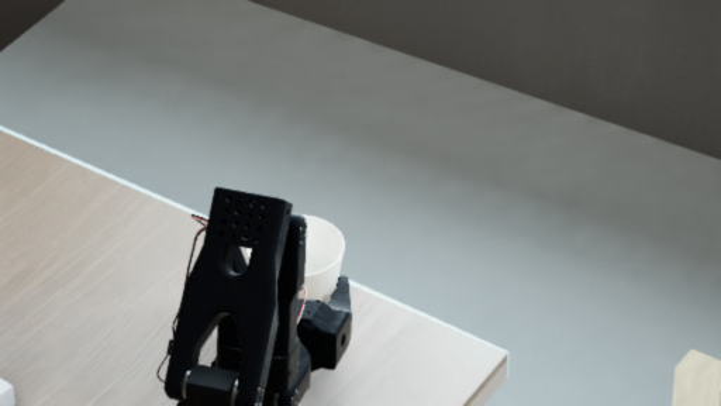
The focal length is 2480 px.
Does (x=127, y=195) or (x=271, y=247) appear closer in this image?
(x=271, y=247)

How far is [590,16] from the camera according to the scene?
2338 mm

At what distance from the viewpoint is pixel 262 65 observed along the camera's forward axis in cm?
247.7

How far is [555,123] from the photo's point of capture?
2390 mm

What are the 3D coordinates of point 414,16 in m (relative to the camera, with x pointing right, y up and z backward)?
(0.054, 0.186, -2.462)

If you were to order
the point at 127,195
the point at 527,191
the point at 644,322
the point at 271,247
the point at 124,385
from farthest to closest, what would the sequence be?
the point at 527,191, the point at 644,322, the point at 127,195, the point at 124,385, the point at 271,247

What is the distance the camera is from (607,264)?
2.222 m

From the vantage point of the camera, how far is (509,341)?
2.143 metres

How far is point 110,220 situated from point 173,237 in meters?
0.056

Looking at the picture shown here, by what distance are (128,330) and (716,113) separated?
70.7 centimetres

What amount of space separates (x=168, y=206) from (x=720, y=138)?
2.005ft

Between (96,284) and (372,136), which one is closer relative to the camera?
(96,284)

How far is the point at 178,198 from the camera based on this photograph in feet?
7.583

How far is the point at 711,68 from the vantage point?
229.4cm

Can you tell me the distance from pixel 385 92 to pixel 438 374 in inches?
26.13

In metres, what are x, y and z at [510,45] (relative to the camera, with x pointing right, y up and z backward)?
(0.146, 0.153, -2.414)

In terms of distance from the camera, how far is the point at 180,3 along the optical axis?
8.423ft

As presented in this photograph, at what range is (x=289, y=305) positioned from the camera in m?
1.662

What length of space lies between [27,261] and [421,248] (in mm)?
447

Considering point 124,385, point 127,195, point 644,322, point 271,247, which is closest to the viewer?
point 271,247

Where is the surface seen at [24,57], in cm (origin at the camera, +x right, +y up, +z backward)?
(-33.9, 14.7, -249.7)

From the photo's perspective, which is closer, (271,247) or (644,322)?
(271,247)

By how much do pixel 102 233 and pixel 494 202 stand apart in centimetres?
47.5
